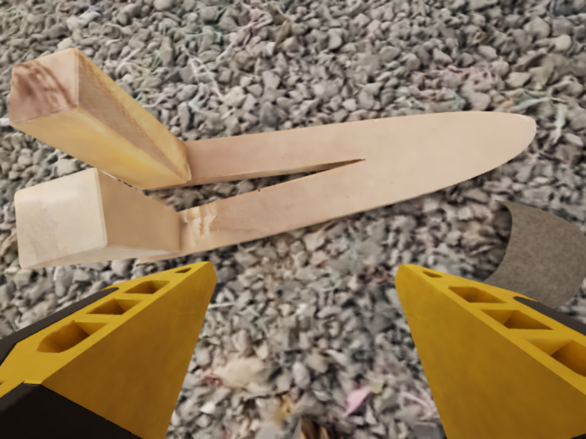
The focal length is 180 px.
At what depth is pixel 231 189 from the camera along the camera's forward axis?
8.69 inches

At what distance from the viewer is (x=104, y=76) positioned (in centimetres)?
13.1

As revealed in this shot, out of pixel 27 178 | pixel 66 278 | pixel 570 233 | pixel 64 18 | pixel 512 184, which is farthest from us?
pixel 64 18

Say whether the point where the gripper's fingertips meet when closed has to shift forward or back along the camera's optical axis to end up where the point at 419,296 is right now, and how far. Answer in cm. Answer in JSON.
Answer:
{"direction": "back", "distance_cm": 1.9}

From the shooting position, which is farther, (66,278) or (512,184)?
(66,278)

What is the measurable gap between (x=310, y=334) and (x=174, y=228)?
0.588ft

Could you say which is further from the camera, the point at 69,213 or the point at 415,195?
the point at 415,195

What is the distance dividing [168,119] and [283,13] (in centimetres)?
21.1

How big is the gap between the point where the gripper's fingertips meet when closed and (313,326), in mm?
133

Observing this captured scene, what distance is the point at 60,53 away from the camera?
116 millimetres

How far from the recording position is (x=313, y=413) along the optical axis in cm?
18.1

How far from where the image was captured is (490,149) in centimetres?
18.5

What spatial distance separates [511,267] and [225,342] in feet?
0.924

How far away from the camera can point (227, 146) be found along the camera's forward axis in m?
0.210

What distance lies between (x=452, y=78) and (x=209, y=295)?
1.087 feet

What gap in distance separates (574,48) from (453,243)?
27.6cm

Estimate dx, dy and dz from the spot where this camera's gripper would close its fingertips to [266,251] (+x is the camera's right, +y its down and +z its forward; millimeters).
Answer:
(-34, 10, 112)

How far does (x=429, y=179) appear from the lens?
7.32 inches

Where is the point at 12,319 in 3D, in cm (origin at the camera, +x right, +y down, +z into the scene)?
(-33.3, 11.9, 21.9)

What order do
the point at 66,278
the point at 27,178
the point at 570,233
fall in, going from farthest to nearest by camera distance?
the point at 27,178 → the point at 66,278 → the point at 570,233

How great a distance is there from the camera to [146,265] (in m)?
0.215

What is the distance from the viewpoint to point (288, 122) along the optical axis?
0.226 metres

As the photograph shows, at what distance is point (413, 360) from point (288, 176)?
0.228 meters

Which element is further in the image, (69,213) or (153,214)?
(153,214)

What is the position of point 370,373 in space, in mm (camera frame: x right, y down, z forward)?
(76, 153, 182)

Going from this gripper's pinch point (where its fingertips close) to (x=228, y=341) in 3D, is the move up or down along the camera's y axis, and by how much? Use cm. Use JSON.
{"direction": "down", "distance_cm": 10.5}

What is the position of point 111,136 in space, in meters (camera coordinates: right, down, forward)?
(-0.130, -0.060, 0.132)
